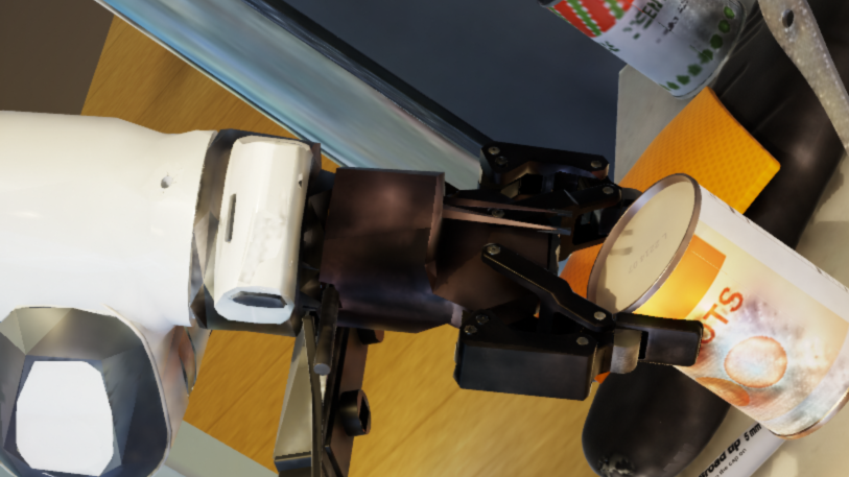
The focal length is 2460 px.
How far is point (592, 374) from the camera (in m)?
1.046
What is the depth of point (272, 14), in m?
1.708
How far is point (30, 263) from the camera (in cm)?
105.3
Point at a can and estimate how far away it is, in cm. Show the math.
Pixel: (812, 360)
Endpoints: (687, 375), (781, 241)
Span in the image = sqrt((781 - 687)**2 + (375 - 241)**2) = 164 px
Physical span ~ 7.2 cm
Depth = focal length * physical span / span in the image = 2460 * 7.2 / 164 = 108.0 cm
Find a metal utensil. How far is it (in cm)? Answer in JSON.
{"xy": [808, 62], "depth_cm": 97.0}
